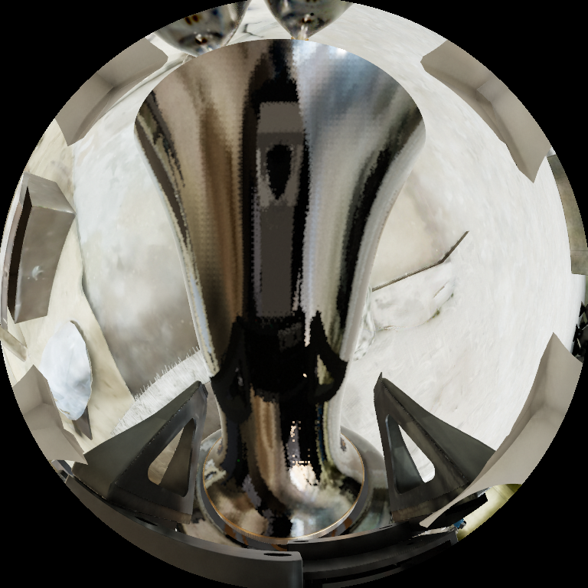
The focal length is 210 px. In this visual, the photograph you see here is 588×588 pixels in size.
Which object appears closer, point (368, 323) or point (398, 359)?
point (368, 323)

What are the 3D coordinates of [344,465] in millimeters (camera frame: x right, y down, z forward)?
(32, 108, 95)

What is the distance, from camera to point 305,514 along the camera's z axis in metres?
0.07

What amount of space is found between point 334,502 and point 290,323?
0.401 feet

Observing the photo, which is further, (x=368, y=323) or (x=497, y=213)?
(x=497, y=213)

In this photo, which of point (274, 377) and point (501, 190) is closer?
point (274, 377)

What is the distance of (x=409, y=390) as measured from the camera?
0.26 m

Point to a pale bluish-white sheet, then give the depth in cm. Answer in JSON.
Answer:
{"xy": [75, 361], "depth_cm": 18.0}

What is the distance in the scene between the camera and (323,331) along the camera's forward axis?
57 mm

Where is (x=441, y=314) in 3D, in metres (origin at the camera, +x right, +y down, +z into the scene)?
(0.217, 0.030, 0.246)

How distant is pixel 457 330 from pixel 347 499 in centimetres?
29.8

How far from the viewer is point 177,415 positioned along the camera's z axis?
62mm

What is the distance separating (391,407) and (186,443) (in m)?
0.10

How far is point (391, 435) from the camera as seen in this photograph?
2.91 inches

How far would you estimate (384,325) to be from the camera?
23.8cm

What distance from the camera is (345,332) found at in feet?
0.21

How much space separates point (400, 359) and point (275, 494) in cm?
23.7

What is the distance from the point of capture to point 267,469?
0.07m
